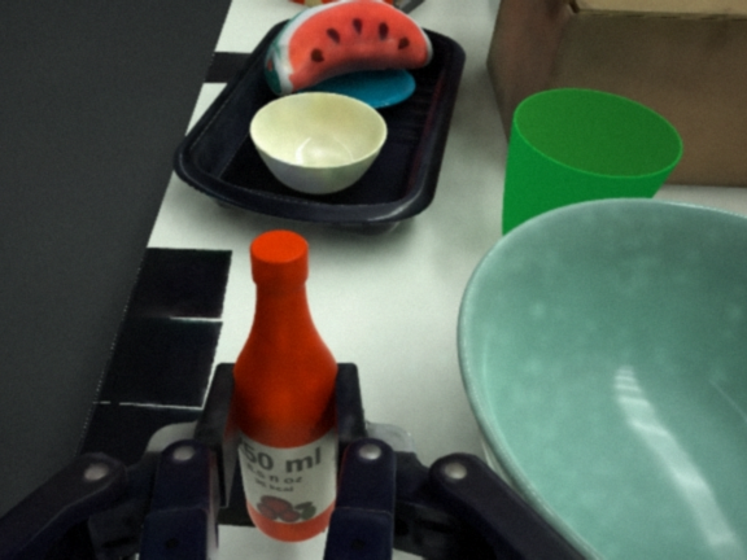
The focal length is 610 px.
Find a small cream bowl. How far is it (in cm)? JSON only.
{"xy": [346, 143], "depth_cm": 39.7}
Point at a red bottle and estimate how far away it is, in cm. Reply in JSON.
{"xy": [298, 503], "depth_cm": 18.5}
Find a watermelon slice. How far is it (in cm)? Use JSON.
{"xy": [336, 46], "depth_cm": 41.9}
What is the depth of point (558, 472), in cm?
24.0
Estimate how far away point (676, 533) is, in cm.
22.6
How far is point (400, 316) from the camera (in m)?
0.31
